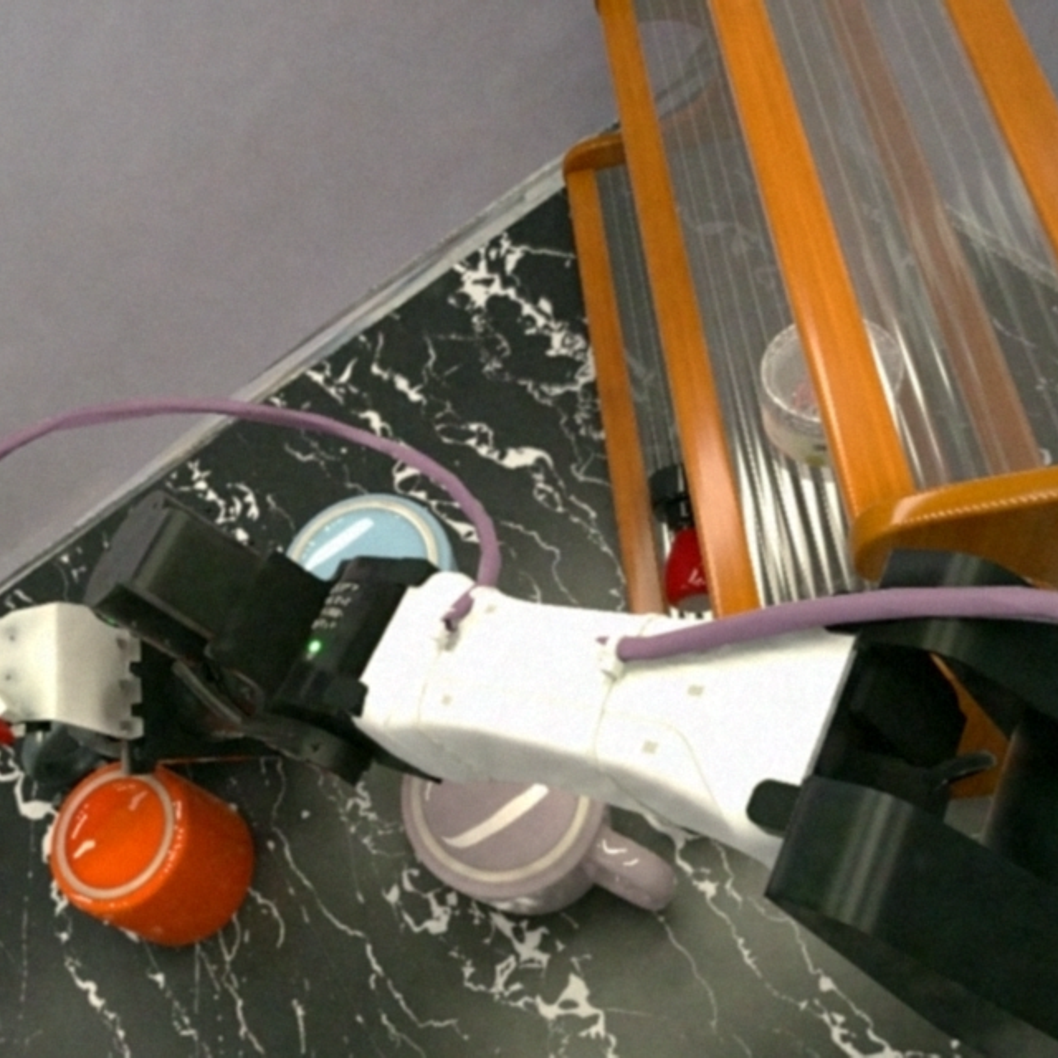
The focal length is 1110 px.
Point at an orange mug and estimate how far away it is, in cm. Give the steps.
Location: (116, 845)
Edge pixels: (52, 803), (243, 899)
Apparent size = √((243 − 52)² + (899 − 803)²) = 214 px
Physical size ≈ 12.2 cm
Depth = focal length × physical size ÷ apparent size = 1110 × 12.2 ÷ 214 = 63.3 cm
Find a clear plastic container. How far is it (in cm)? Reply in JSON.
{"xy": [791, 450], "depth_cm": 48.7}
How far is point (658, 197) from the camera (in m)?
0.604
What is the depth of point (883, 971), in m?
0.252
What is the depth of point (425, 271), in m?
0.868
